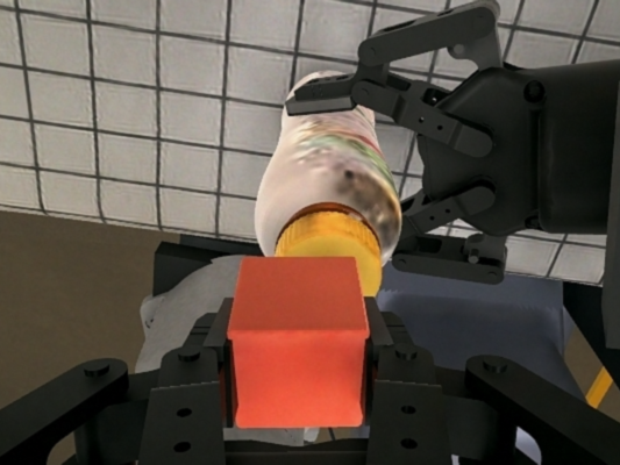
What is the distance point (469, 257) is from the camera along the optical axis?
0.26 meters

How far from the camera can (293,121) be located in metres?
0.27

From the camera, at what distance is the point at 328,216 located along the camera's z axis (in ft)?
0.57

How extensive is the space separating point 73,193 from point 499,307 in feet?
1.65

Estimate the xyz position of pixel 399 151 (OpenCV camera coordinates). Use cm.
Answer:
(6.8, -6.1, 37.6)

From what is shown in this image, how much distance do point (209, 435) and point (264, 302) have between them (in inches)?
2.23

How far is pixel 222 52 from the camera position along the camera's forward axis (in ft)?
1.14

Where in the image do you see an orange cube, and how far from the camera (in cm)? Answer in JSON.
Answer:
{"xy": [290, 355], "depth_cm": 12.5}

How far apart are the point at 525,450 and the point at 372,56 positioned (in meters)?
0.44

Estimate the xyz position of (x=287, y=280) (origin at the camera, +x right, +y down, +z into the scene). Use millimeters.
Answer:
(-6, 14, 140)

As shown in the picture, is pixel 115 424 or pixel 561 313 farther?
pixel 561 313

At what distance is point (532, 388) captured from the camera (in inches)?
3.86

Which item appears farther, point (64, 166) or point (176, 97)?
point (64, 166)

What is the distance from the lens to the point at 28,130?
37.9cm

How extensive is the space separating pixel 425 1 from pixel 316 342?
279mm

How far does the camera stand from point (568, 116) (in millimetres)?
191

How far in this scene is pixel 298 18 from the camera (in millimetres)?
333

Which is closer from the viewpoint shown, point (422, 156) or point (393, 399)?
point (393, 399)
